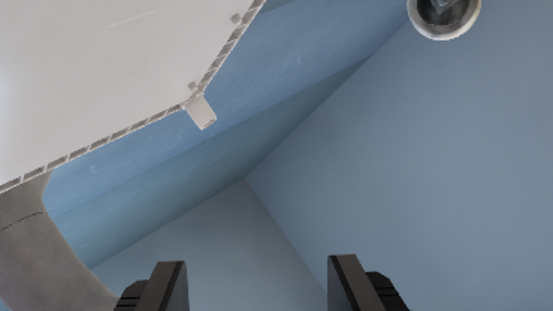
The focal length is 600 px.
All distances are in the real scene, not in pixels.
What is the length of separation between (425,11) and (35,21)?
0.213 m

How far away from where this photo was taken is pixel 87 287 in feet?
2.430

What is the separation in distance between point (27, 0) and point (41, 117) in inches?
5.14

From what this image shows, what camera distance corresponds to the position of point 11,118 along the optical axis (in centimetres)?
36.1

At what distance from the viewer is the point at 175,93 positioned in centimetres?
52.1

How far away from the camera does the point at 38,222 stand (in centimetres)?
77.8

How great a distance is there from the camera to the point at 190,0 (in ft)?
1.246

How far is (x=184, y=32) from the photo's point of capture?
417mm

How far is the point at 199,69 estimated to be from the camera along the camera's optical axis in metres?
0.506

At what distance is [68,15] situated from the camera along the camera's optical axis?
0.303 m

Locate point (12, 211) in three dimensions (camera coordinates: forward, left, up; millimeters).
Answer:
(763, 342, -73)

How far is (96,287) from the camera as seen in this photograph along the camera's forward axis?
747mm

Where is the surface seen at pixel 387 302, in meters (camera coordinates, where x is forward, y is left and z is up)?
(0.131, -0.025, -0.033)

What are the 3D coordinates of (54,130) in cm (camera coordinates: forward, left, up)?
(42.0, 15.7, 1.7)
